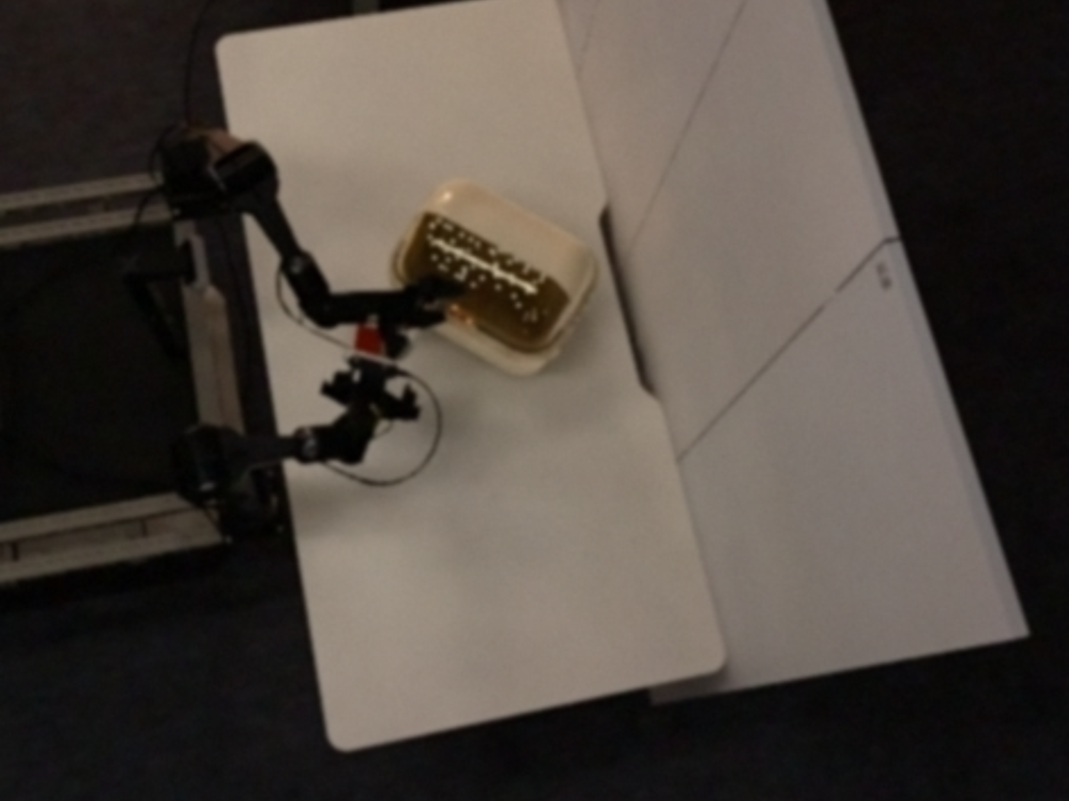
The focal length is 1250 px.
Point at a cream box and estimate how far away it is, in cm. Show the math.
Position in the image: (477, 237)
Opposite edges: (406, 227), (575, 324)
Apparent size = √((575 − 406)² + (324 − 227)²) = 195 px
Real size ≈ 34.3 cm
Depth = focal length × real size / apparent size = 1250 × 34.3 / 195 = 219.9 cm
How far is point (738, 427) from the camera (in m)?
1.90
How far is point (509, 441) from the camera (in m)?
2.27
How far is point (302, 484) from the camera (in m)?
2.23
